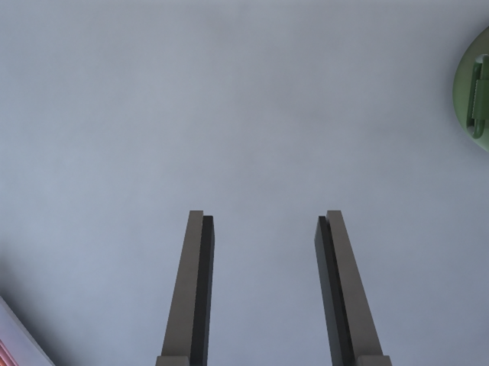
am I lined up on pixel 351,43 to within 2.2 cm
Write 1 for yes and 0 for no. 0
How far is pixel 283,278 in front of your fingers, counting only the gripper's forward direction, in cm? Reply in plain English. Roughly 6.8 cm.
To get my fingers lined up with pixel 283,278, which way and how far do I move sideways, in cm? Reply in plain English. Should be 2.0 cm right.
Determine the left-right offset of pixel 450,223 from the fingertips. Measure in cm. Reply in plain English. Best guess: 11.1 cm right.
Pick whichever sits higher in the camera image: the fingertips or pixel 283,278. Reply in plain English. The fingertips are higher in the camera image.
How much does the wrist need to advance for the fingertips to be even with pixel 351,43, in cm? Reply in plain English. 13.1 cm in the pointing direction.
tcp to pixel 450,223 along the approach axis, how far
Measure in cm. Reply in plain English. 7.0 cm in the pointing direction.
